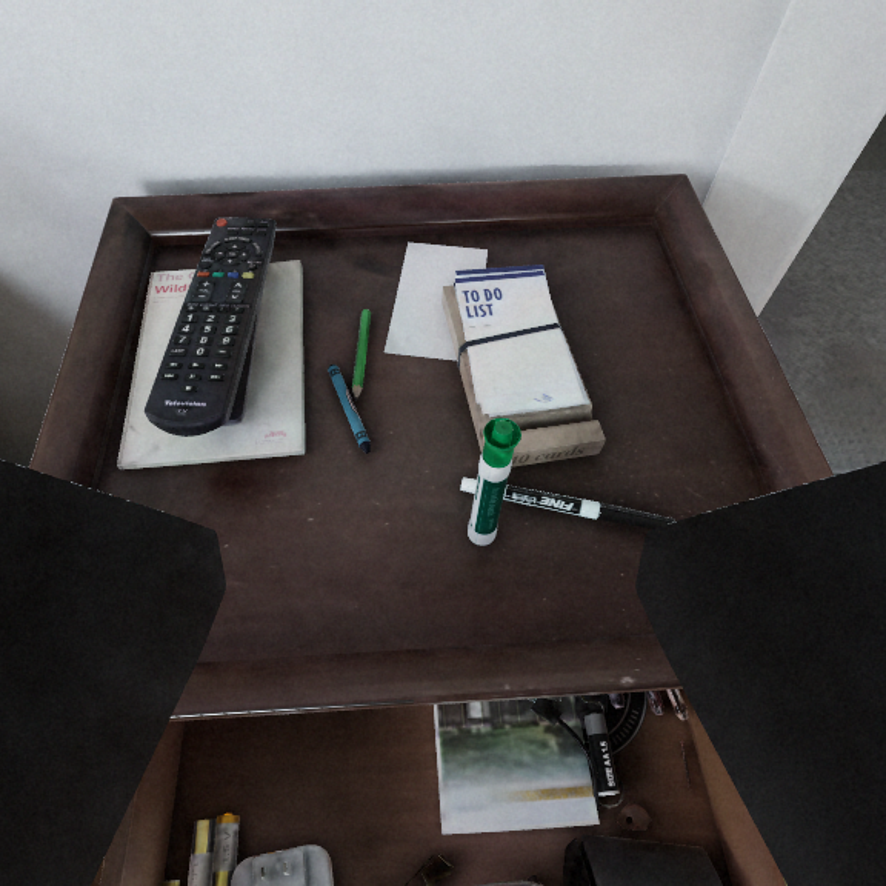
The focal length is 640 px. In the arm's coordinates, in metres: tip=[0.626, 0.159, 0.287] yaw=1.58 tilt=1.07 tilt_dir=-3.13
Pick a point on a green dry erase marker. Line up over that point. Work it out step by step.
Green dry erase marker: pixel (477, 534)
Going straight down, the gripper lands at: (420, 786)
Offset right in the picture ≈ 0.035 m
Offset up in the picture ≈ 0.127 m
Picture right, in the arm's axes = (cos(yaw), sin(yaw)) = (cos(1.58), sin(1.58)) = (-0.009, 1.000)
Picture up, in the arm's axes = (-sin(yaw), cos(yaw)) = (-1.000, -0.009)
Move = offset right × picture right + offset up × picture up = 0.035 × (-0.009, 1.000) + 0.127 × (-1.000, -0.009) = (-0.127, 0.034) m
New position = tip + move = (0.626, 0.159) + (-0.127, 0.034) = (0.499, 0.193) m
Length of the move = √((-0.127)² + 0.034²) = 0.131 m
Lined up before the move (within 0.02 m)? 0.131 ≥ 0.02, so no
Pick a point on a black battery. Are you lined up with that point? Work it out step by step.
Black battery: pixel (608, 779)
Going straight down, the gripper lands at: (420, 786)
Offset right in the picture ≈ 0.122 m
Offset up in the picture ≈ 0.003 m
Picture right, in the arm's axes = (cos(yaw), sin(yaw)) = (cos(1.58), sin(1.58)) = (-0.009, 1.000)
Picture up, in the arm's axes = (-sin(yaw), cos(yaw)) = (-1.000, -0.009)
Move = offset right × picture right + offset up × picture up = 0.122 × (-0.009, 1.000) + 0.003 × (-1.000, -0.009) = (-0.004, 0.122) m
New position = tip + move = (0.626, 0.159) + (-0.004, 0.122) = (0.622, 0.281) m
Length of the move = √((-0.004)² + 0.122²) = 0.122 m
Lined up (within 0.02 m)? 0.122 ≥ 0.02, so no
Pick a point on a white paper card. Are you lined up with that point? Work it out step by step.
White paper card: pixel (413, 331)
Going straight down, the gripper lands at: (420, 786)
Offset right in the picture ≈ -0.005 m
Offset up in the picture ≈ 0.306 m
Picture right, in the arm's axes = (cos(yaw), sin(yaw)) = (cos(1.58), sin(1.58)) = (-0.009, 1.000)
Picture up, in the arm's axes = (-sin(yaw), cos(yaw)) = (-1.000, -0.009)
Move = offset right × picture right + offset up × picture up = -0.005 × (-0.009, 1.000) + 0.306 × (-1.000, -0.009) = (-0.306, -0.008) m
New position = tip + move = (0.626, 0.159) + (-0.306, -0.008) = (0.320, 0.151) m
Length of the move = √((-0.306)² + (-0.008)²) = 0.306 m
Lined up (within 0.02 m)? 0.306 ≥ 0.02, so no
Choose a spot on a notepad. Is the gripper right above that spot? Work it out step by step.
Notepad: pixel (516, 308)
Going straight down, the gripper lands at: (420, 786)
Offset right in the picture ≈ 0.073 m
Offset up in the picture ≈ 0.308 m
Picture right, in the arm's axes = (cos(yaw), sin(yaw)) = (cos(1.58), sin(1.58)) = (-0.009, 1.000)
Picture up, in the arm's axes = (-sin(yaw), cos(yaw)) = (-1.000, -0.009)
Move = offset right × picture right + offset up × picture up = 0.073 × (-0.009, 1.000) + 0.308 × (-1.000, -0.009) = (-0.309, 0.070) m
New position = tip + move = (0.626, 0.159) + (-0.309, 0.070) = (0.317, 0.229) m
Length of the move = √((-0.309)² + 0.070²) = 0.317 m
Lined up (within 0.02 m)? 0.317 ≥ 0.02, so no
